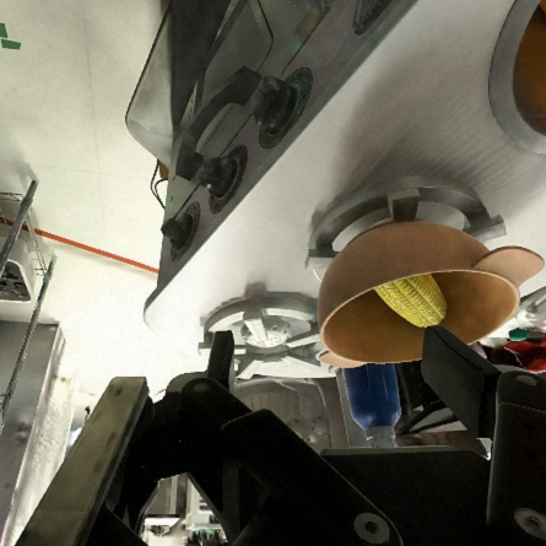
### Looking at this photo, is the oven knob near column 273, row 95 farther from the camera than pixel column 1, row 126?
No.

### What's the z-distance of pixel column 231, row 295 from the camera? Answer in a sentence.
The z-distance from the camera to pixel column 231, row 295 is 37.4 centimeters.

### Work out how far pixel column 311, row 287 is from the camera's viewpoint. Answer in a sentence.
The camera sees pixel column 311, row 287 at a depth of 37.4 centimeters.

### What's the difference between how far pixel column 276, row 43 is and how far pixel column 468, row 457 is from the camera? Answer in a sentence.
The front-to-back separation from pixel column 468, row 457 back to pixel column 276, row 43 is 23.0 centimeters.

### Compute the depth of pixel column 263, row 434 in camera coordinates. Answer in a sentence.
By my estimate, pixel column 263, row 434 is 9.0 centimeters from the camera.

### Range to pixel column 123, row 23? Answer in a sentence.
The distance from the camera to pixel column 123, row 23 is 97.4 centimeters.

